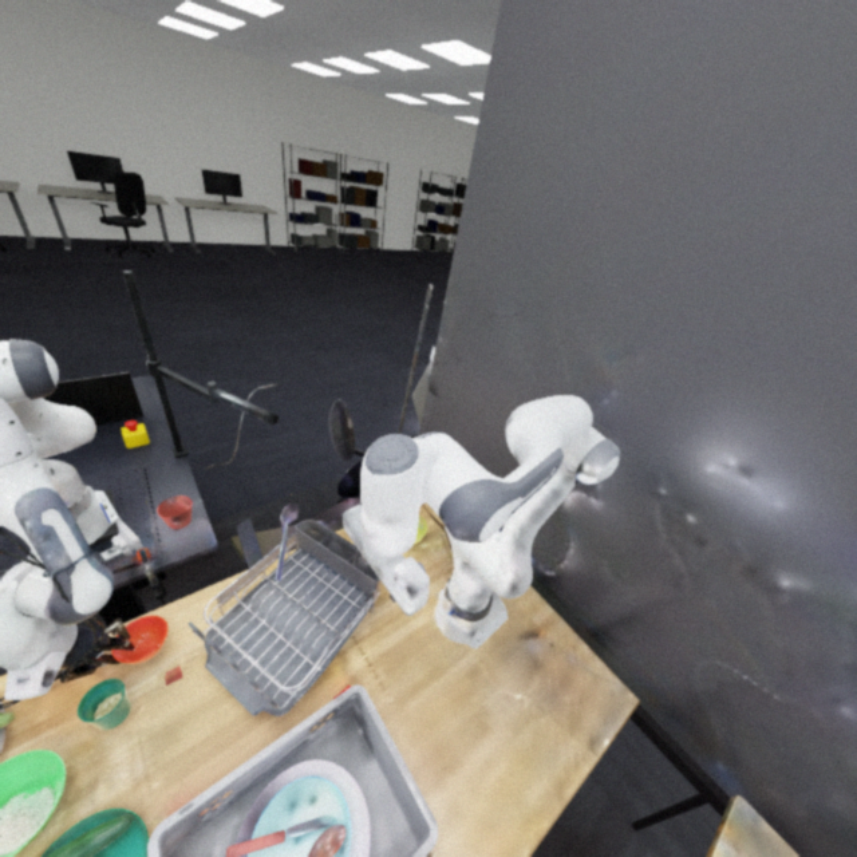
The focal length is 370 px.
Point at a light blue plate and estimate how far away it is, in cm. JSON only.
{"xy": [319, 790], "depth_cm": 74.7}
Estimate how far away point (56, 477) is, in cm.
91.2
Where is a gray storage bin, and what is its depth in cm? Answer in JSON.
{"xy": [374, 754], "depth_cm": 80.9}
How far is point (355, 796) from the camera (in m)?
0.744
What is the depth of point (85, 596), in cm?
64.9
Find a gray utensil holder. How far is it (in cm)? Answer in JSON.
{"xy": [334, 559], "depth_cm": 104.5}
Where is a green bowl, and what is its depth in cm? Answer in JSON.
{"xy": [39, 766], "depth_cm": 69.9}
